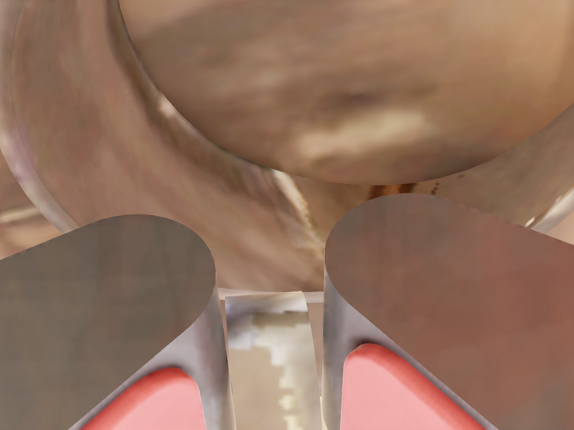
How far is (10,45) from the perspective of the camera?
124 mm

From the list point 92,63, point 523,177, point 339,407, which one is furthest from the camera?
point 523,177

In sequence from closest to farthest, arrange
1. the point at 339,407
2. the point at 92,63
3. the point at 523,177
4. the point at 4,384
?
1. the point at 4,384
2. the point at 339,407
3. the point at 92,63
4. the point at 523,177

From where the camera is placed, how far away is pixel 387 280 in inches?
3.98

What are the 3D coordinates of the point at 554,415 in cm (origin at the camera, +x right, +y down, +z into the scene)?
(3.0, 2.3, 8.7)

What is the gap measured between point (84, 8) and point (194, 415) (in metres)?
0.083

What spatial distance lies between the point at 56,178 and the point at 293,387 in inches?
2.59

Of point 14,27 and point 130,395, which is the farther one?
point 14,27

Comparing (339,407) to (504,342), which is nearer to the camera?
(504,342)

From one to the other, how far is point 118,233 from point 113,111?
5.9 cm

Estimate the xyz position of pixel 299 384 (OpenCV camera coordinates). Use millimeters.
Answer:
(2, 26, 117)

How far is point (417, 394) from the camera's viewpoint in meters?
0.091

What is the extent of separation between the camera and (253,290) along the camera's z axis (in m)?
0.176

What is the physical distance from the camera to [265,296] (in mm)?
128

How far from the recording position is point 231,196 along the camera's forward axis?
184 mm

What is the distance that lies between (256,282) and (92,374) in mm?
88

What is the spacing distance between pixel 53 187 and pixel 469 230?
3.26 inches

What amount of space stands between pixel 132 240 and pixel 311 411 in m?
0.038

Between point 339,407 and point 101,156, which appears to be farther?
point 101,156

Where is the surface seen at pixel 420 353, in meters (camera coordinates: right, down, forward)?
(0.016, 0.017, 0.093)

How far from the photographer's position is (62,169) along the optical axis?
0.150m

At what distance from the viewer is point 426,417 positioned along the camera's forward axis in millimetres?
92

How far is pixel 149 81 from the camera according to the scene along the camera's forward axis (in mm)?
170
